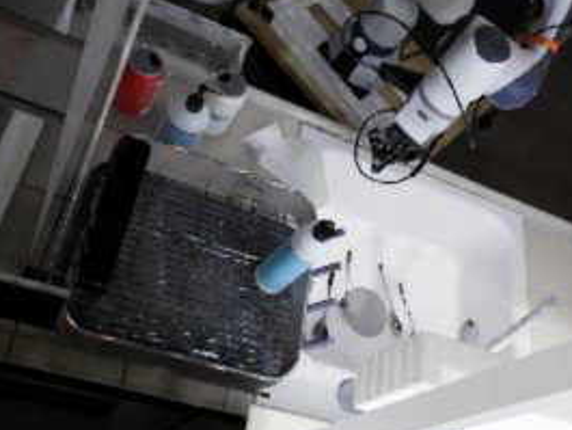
The depth of the blue bottle @ (288, 251) is 35.2 inches.
From where the picture was taken, the point at (134, 126) is about 43.2 inches away.
Compared with the point at (270, 359), the paper towel @ (305, 178) is farther from the lens by 7.9 inches.
The actual distance between the paper towel @ (305, 178) and the blue bottle @ (288, 251) is close to 12.9 inches.
In camera coordinates, the point at (210, 331) has a depth of 36.8 inches.
